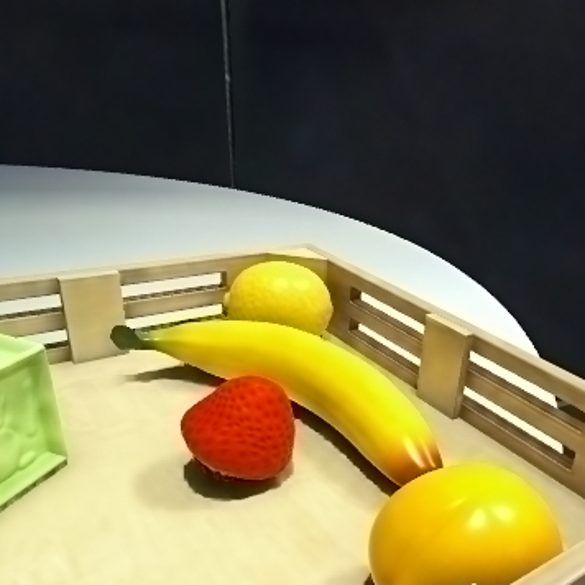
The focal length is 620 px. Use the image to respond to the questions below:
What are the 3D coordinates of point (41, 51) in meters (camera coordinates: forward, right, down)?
(1.060, -0.352, -0.337)

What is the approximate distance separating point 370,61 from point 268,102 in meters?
0.21

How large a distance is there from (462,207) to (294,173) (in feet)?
1.36

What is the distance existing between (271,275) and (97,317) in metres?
0.10

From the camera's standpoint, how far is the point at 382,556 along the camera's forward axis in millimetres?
170

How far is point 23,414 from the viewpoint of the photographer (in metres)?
0.26

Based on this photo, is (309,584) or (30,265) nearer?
(309,584)

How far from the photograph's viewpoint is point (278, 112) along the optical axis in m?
1.21

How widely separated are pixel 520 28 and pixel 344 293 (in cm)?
116.9

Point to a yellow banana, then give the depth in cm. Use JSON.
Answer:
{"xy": [239, 344], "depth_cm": 32.6}

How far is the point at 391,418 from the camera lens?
255 millimetres

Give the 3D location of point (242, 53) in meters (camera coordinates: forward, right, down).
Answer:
(1.154, -0.069, -0.388)

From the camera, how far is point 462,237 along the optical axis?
57.01 inches

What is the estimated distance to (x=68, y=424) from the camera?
1.000 feet

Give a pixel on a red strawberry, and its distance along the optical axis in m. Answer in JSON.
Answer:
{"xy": [258, 436], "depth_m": 0.241}

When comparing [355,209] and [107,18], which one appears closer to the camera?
[107,18]

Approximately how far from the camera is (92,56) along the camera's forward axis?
1.08 meters

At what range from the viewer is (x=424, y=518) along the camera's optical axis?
0.544 ft

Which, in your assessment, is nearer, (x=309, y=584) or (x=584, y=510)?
(x=309, y=584)
